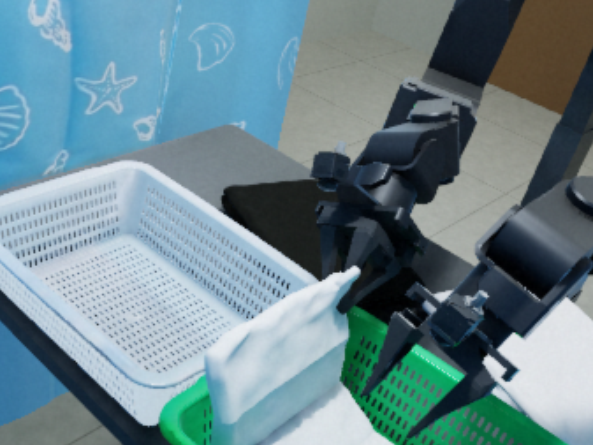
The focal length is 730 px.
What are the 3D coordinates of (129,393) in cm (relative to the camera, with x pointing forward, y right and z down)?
(68.6, -16.1, 16.4)

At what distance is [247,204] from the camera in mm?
1027

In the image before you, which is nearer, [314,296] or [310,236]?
[314,296]

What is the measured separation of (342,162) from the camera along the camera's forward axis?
2.211 feet

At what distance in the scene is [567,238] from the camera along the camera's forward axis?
1.885ft

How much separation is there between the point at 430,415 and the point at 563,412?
12.25 inches

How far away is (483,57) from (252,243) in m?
0.446

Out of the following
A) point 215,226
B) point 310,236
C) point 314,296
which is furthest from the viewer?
point 310,236

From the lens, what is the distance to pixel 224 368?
58.1cm

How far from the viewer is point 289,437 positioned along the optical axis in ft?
2.249

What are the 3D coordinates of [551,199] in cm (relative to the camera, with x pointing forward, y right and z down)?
(60.7, 20.4, -1.7)

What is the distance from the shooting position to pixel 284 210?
3.390ft

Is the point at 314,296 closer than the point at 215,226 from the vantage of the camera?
Yes

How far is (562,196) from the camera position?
616 mm

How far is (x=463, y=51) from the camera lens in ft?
3.456

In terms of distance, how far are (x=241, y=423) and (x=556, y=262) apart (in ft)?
0.931

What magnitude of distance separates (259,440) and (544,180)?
0.792 m
